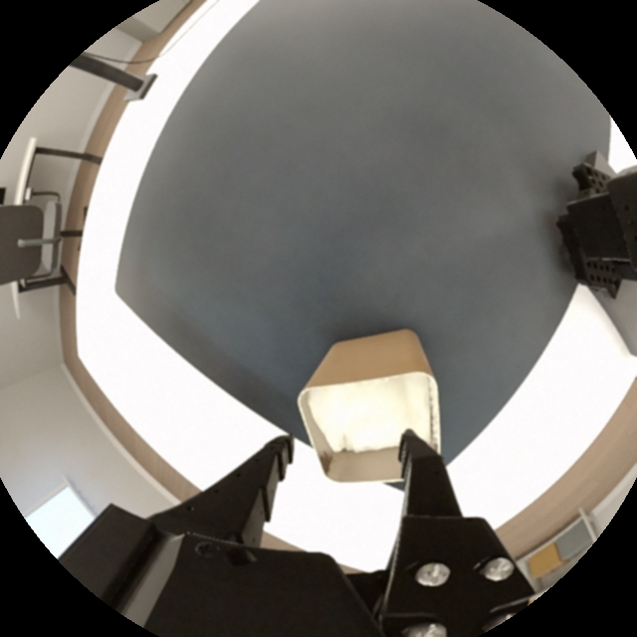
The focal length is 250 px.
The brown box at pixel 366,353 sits 7.3 cm from the gripper's fingertips.
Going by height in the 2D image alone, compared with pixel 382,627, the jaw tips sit higher.
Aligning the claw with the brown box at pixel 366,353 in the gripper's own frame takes 2.8 cm to the right and 2.4 cm up.
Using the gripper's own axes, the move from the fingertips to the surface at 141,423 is 32.4 cm to the left, 15.7 cm down and 23.2 cm forward.
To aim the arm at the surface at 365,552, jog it 7.6 cm to the right and 35.2 cm down.
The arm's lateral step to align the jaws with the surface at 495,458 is 18.6 cm to the right.
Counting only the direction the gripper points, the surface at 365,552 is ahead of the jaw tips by 15.1 cm.
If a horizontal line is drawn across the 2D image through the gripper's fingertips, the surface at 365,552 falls below it.
